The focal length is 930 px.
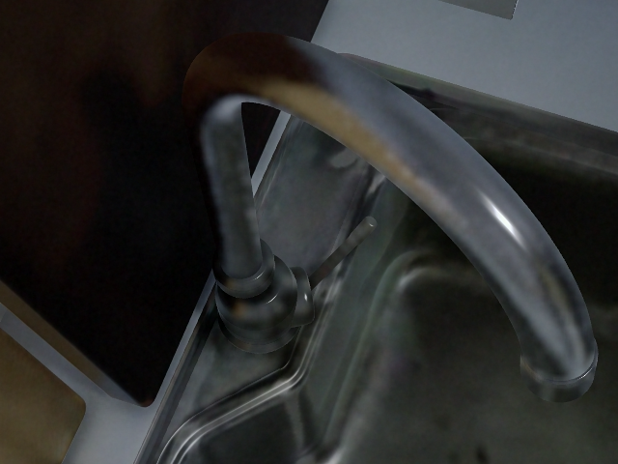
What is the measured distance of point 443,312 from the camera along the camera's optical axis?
744 mm

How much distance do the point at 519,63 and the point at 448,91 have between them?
5.0cm

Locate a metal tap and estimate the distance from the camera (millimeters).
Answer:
(274, 290), 510 millimeters

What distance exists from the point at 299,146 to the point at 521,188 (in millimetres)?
161

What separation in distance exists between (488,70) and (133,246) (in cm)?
28.2

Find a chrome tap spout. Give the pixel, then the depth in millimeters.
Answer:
(550, 336), 276 millimeters

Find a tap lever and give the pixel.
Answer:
(365, 225)

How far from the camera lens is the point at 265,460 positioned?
24.98 inches

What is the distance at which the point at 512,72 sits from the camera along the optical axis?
2.006 feet

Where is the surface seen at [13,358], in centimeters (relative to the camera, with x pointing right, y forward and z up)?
(-13.8, 43.4, -5.9)

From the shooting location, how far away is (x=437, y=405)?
28.08 inches

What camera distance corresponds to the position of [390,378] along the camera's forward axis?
72.2 cm

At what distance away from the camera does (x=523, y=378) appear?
309 millimetres

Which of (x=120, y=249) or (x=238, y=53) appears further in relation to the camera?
(x=120, y=249)

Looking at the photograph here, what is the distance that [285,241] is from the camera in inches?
22.87

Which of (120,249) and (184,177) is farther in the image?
(184,177)

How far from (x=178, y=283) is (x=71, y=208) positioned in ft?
0.39

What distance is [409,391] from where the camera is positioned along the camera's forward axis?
718 mm

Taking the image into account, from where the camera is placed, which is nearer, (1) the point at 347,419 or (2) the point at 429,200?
(2) the point at 429,200

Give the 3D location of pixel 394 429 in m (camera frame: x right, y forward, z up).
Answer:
(0.065, 0.705, -0.150)
